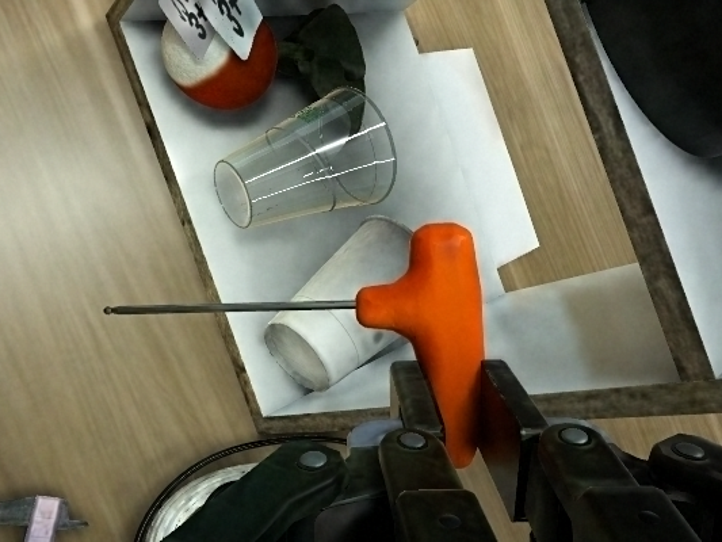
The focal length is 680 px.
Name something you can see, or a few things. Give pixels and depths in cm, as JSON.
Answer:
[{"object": "silver caliper", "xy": [41, 514], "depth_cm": 36.8}]

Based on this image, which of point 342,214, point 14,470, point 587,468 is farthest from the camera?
point 342,214

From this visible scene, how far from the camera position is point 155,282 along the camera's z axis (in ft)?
1.465

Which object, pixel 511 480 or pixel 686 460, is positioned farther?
pixel 511 480

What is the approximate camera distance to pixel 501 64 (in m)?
0.760

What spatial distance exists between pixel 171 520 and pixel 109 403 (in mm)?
81

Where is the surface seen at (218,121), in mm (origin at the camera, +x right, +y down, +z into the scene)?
(-103, -109, 487)

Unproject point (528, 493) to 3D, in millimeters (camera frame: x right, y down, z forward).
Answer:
(33, 44, 135)

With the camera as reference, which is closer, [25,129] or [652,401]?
[652,401]

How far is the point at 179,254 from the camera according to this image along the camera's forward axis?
1.516ft

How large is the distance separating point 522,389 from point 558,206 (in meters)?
0.655

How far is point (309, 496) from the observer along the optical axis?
0.109m

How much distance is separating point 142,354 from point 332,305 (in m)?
0.297

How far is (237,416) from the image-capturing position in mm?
464

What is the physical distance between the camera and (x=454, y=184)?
63.9 cm

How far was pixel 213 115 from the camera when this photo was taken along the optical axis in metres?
0.485

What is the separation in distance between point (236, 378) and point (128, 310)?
30.9cm

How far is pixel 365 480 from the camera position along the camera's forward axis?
0.121 meters
